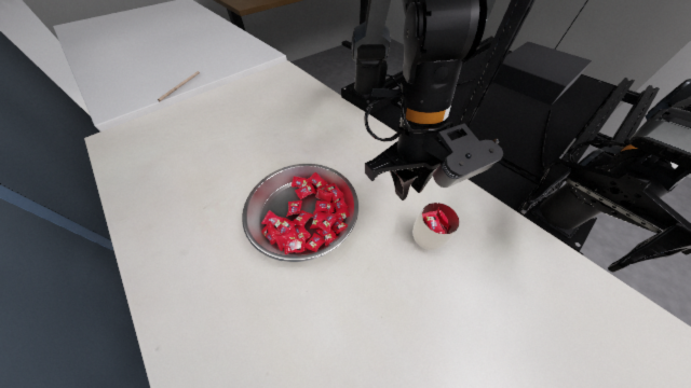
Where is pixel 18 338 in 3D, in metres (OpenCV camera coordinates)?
(-0.723, 0.322, 0.508)

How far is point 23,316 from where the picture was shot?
542 mm

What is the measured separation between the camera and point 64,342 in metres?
0.589

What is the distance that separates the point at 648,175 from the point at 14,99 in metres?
2.066

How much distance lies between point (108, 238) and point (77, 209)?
0.163 m

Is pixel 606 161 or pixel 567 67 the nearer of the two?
pixel 606 161

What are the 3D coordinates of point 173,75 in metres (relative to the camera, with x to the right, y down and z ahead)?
(-0.610, -0.418, 0.812)

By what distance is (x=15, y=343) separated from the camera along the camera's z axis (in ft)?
1.634

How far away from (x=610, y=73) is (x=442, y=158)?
1745 mm

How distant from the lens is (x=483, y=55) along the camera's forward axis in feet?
3.315

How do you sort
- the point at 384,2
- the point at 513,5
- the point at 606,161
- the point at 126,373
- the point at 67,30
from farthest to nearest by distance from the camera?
1. the point at 67,30
2. the point at 126,373
3. the point at 384,2
4. the point at 513,5
5. the point at 606,161

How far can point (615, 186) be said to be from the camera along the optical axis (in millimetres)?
294

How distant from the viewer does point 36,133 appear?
3.389 feet

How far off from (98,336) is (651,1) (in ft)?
8.234

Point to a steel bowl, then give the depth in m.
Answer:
[272,199], 0.518 m

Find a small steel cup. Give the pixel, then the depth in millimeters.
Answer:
[428, 235], 402 millimeters

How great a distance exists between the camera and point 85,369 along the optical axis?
595 mm

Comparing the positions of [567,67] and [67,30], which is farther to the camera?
[67,30]

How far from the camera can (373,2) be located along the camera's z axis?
0.479 metres
